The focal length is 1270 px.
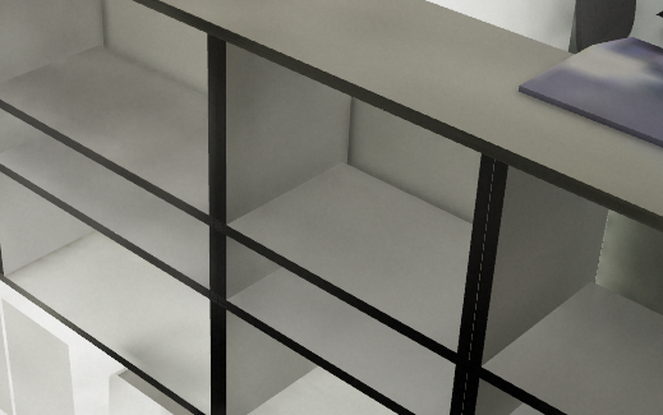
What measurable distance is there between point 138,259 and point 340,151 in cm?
61.5

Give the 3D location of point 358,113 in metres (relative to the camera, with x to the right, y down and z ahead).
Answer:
(0.041, -0.145, 1.943)

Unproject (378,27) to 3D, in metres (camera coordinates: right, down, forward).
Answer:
(0.062, -0.238, 1.679)

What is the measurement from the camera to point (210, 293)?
6.280 feet

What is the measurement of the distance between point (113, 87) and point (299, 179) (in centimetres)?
44.5

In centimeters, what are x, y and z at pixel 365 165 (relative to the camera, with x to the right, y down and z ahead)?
(5.4, -6.6, 197.5)

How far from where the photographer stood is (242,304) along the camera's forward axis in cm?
188.4

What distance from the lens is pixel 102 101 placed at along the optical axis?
2.123 meters

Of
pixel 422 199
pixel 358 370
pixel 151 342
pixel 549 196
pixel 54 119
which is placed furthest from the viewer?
pixel 151 342

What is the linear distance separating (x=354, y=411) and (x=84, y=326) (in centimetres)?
51.4

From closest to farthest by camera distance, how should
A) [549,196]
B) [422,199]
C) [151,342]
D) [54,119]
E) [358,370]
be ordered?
[549,196] < [358,370] < [422,199] < [54,119] < [151,342]

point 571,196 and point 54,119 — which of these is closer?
point 571,196

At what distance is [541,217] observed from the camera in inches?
60.66

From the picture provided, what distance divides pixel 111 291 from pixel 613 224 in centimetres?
98.5

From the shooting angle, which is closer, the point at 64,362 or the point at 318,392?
the point at 318,392

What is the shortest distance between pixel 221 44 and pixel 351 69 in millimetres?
205

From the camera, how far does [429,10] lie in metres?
1.731

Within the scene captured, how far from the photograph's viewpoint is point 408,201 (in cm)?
189.6

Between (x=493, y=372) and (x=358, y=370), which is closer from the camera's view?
(x=493, y=372)

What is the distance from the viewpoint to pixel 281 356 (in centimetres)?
207.1

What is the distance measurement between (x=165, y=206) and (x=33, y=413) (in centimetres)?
64.2

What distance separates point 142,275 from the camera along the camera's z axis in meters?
2.372

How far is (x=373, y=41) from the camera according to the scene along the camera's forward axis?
1.641 meters
